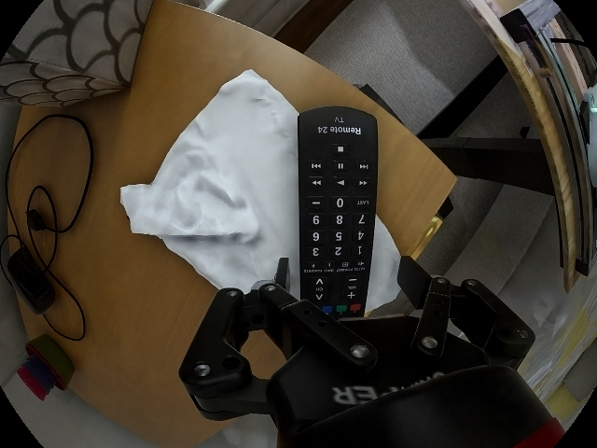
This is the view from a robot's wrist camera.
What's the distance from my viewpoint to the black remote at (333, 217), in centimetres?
14.2 centimetres
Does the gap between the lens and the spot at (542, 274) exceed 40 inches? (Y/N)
N
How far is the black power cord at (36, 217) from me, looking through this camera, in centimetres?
14.7 centimetres
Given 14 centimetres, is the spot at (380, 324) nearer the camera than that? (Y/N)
Y
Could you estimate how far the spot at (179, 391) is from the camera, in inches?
9.0 inches
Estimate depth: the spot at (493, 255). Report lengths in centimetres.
68.9 centimetres
